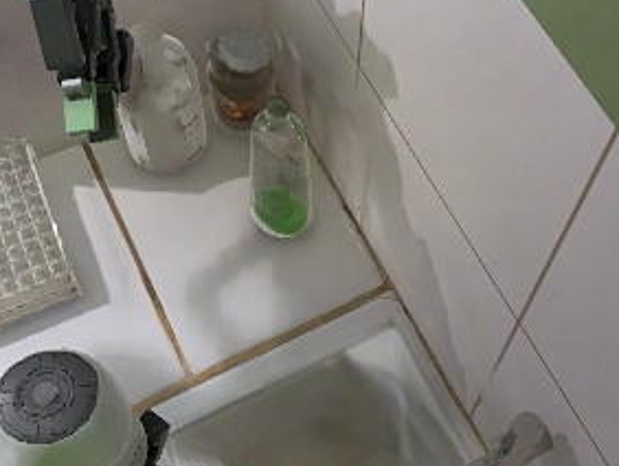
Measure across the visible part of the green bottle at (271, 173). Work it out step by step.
Actual size ≈ 6.7 cm
Edges: (250, 173), (309, 173)
Apparent size = 309 - 250 = 59 px
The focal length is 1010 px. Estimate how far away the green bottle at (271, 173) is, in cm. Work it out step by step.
Distance = focal length × actual size / apparent size = 1010 × 6.7 / 59 = 114.7 cm
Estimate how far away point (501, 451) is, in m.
0.905
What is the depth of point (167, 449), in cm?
109.5
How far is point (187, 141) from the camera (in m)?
1.215
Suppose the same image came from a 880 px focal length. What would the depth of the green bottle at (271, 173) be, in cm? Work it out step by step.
Distance = focal length × actual size / apparent size = 880 × 6.7 / 59 = 99.9 cm
